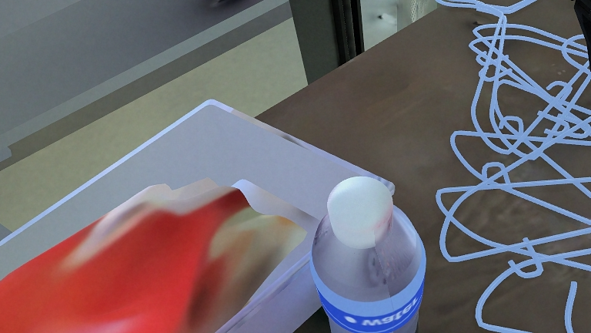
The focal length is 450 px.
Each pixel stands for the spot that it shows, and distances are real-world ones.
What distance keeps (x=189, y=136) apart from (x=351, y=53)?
634 millimetres

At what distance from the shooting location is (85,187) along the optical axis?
39.8cm

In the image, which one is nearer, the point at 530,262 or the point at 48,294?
the point at 48,294

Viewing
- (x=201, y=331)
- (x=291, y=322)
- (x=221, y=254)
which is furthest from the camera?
(x=291, y=322)

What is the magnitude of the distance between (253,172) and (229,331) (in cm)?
21.2

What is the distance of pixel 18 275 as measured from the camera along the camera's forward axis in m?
0.340

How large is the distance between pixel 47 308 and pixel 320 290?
192 mm

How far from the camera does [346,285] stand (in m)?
0.236

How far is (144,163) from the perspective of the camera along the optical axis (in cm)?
42.2

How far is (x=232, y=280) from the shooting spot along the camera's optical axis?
33.4cm

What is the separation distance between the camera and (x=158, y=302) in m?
0.316

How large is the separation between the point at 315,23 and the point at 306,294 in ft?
2.220

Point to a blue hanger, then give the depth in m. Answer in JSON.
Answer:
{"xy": [539, 241], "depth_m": 0.378}

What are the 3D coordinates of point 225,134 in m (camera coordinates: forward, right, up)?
(0.459, -0.072, 0.033)

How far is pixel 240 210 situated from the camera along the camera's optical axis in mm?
374

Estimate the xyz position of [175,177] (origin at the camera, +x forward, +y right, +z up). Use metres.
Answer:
(0.454, -0.122, -0.011)

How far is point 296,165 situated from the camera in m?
0.408

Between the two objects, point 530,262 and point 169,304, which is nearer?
point 169,304
